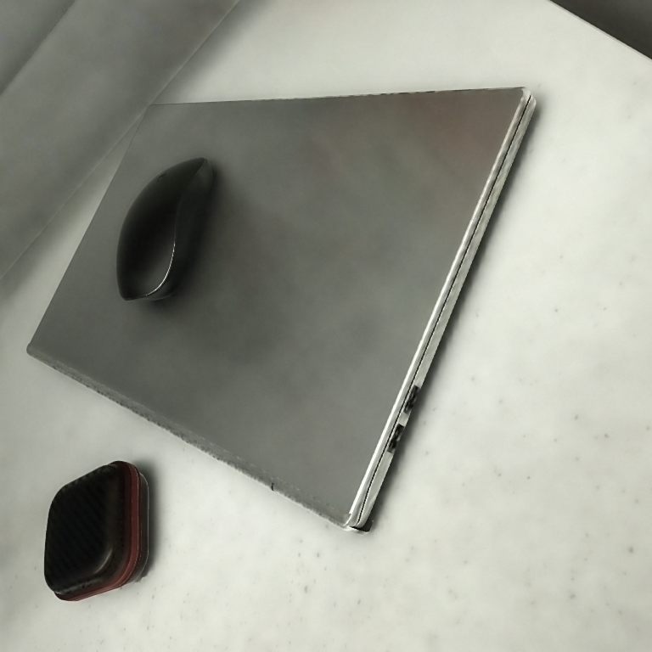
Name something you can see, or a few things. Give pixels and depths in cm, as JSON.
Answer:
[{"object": "silver laptop", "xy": [224, 367], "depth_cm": 40.3}, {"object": "black computer mouse", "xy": [160, 245], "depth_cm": 44.8}]

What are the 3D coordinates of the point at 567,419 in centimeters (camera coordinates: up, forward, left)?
(-3.9, 29.1, -10.0)

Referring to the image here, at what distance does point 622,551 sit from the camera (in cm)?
25.9

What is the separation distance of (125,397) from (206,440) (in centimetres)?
9.0

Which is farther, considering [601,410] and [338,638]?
[338,638]

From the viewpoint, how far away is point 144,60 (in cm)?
61.2

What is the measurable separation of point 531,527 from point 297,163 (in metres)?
0.258

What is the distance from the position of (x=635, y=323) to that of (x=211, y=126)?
34.3 centimetres

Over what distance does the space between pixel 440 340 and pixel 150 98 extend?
16.58 inches

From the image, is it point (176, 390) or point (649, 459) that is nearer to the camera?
point (649, 459)

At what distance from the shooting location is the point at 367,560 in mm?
323

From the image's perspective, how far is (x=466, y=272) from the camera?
0.337 meters

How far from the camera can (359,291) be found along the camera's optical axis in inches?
14.20

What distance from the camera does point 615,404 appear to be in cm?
28.1

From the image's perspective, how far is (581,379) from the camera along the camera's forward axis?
0.293 meters

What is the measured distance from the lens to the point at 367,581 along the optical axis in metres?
0.319

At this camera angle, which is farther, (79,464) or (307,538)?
(79,464)

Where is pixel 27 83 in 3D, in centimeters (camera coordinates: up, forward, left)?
(20.3, 58.7, 25.0)
